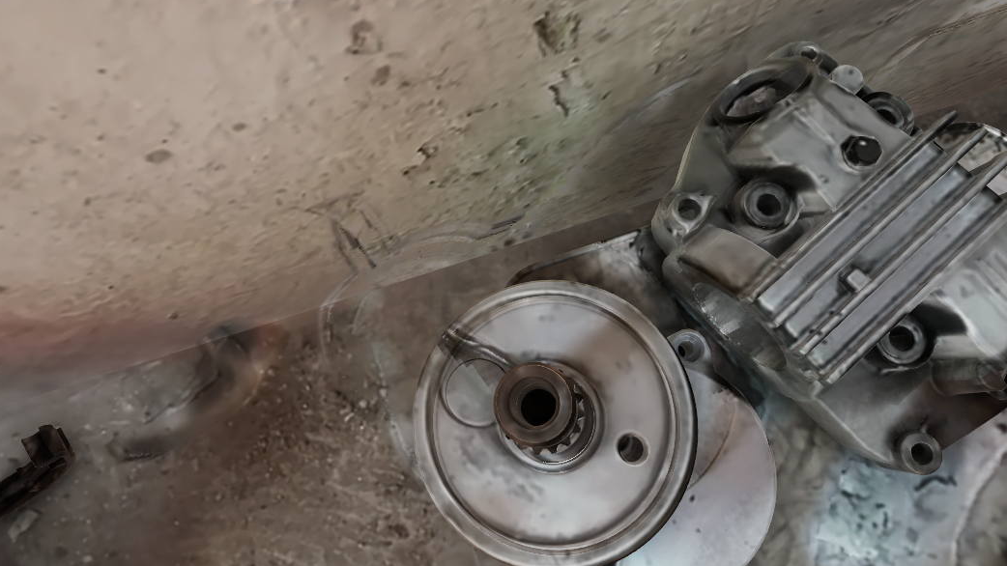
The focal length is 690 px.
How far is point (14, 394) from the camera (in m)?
0.535
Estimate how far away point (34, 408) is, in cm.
56.0
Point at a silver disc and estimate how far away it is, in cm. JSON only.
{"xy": [536, 486], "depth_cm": 23.4}
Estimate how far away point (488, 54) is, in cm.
26.5
